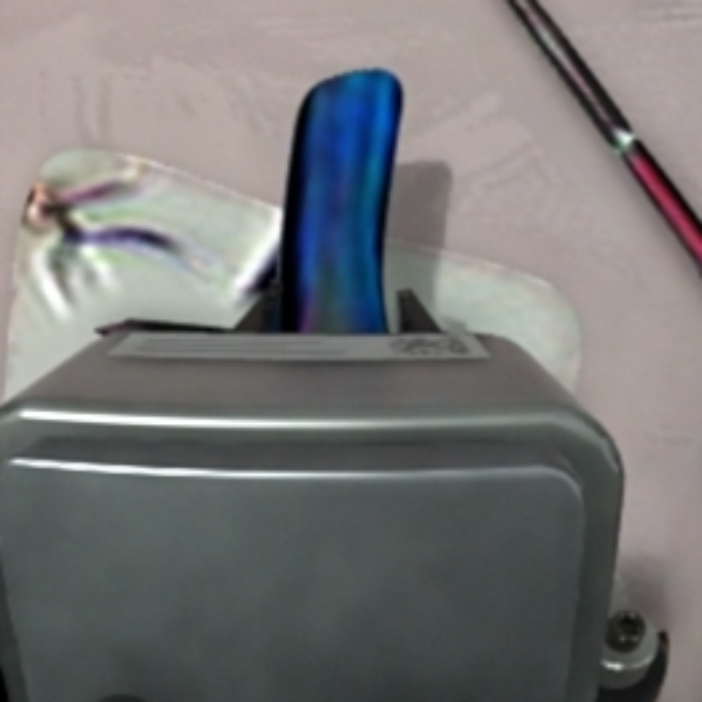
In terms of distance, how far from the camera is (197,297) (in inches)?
10.49

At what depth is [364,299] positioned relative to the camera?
186 mm

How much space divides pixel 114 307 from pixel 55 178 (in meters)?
0.051

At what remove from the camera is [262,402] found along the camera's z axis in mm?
46

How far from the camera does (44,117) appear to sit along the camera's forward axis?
261 mm

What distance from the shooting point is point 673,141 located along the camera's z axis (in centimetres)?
28.8

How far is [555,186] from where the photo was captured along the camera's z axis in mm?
282

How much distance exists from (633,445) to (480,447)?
0.865 ft

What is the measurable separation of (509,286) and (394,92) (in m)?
0.114

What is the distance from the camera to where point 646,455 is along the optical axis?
0.939ft

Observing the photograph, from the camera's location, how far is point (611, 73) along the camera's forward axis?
285 millimetres

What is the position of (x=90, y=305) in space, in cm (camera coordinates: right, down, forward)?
(-9.1, -1.4, 26.2)

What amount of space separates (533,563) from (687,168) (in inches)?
11.36

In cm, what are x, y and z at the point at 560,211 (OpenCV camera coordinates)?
(7.9, -5.1, 28.3)

